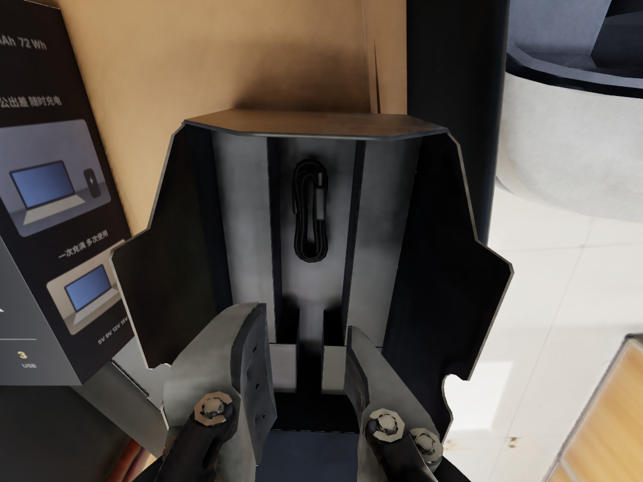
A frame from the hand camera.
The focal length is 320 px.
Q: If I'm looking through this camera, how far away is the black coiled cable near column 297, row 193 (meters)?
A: 0.183 m
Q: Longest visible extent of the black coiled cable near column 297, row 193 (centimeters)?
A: 6.1 cm
